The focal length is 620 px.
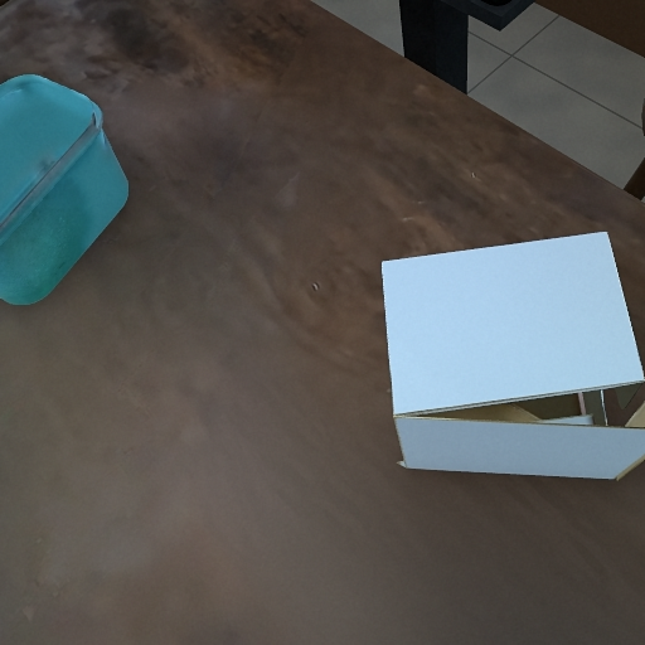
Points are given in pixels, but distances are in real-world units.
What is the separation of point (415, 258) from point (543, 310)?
0.179ft

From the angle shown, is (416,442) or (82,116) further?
(82,116)

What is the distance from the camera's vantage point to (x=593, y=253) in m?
0.24

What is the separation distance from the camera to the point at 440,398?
23.0 centimetres

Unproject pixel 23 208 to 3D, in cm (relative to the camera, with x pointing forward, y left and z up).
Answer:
(36.2, 17.4, 6.6)

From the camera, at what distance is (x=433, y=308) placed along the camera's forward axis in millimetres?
246

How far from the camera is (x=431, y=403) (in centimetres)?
22.9

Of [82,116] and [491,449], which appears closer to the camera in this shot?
[491,449]

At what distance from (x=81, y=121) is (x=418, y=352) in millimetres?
302

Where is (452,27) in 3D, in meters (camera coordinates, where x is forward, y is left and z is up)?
(0.547, -0.115, 0.260)

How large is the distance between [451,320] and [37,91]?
1.100ft

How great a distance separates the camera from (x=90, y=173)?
39.3 centimetres

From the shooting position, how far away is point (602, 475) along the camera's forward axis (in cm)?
29.2

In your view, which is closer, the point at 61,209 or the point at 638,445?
the point at 638,445

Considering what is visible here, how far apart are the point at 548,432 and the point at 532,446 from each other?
0.077 feet

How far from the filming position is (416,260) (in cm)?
25.7

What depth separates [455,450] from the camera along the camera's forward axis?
10.67 inches
